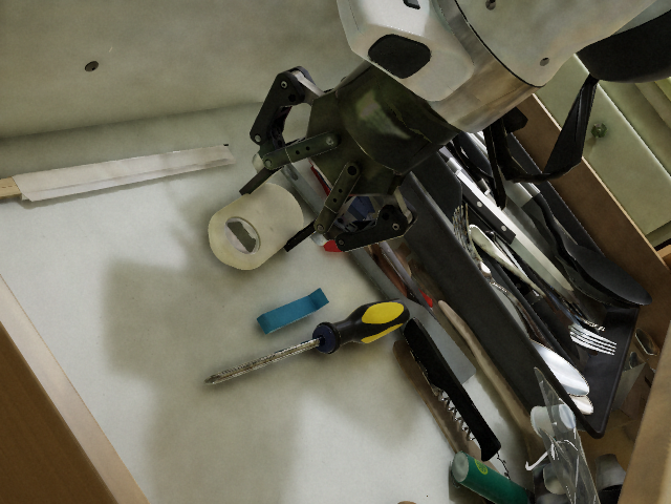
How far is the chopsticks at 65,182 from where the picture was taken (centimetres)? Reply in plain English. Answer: It's about 40.1cm away.
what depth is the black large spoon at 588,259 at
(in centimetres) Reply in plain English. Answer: Depth: 84.0cm.
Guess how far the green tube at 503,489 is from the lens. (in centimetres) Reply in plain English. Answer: About 49.3cm from the camera.
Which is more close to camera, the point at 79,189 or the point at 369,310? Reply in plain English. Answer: The point at 79,189, I think.
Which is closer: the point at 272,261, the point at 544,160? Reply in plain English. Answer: That's the point at 272,261.
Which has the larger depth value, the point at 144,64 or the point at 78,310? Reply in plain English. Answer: I think the point at 144,64.
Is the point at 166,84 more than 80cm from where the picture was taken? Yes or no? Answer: no
